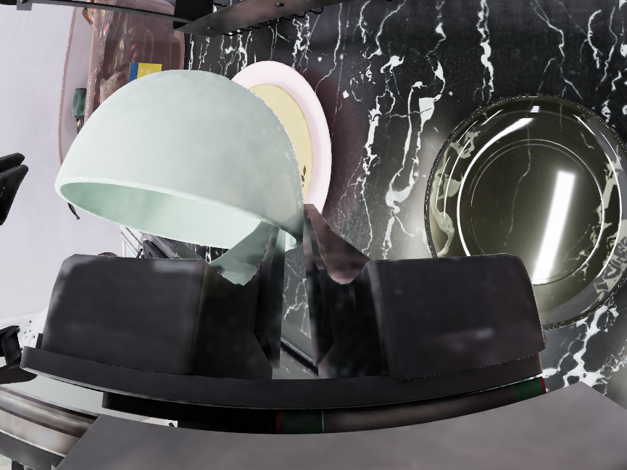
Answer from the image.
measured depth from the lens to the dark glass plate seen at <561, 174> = 19 centimeters.
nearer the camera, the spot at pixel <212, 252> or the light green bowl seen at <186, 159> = The light green bowl seen at <186, 159>.
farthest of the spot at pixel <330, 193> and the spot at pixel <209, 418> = The spot at pixel <330, 193>.
